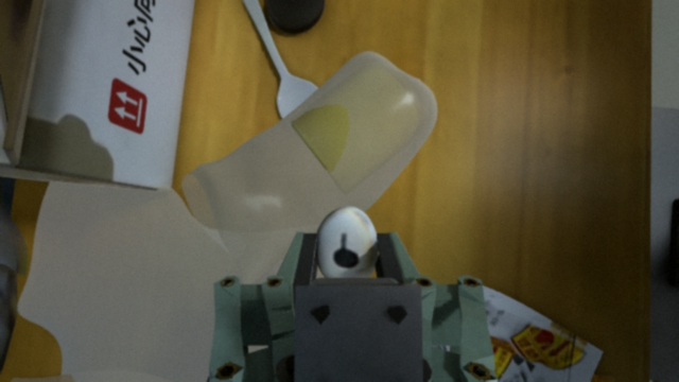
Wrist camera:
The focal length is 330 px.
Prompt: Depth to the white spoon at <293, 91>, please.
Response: 31.6 cm

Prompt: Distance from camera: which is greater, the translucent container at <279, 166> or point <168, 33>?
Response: point <168, 33>

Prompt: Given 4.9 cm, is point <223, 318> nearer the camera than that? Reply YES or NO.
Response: NO

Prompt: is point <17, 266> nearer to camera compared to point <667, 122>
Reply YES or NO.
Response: YES

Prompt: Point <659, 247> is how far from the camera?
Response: 63.5 cm

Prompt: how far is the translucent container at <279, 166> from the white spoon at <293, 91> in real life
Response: 10.7 cm

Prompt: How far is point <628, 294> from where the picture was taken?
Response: 28.9 cm

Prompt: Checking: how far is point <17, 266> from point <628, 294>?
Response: 54.8 cm

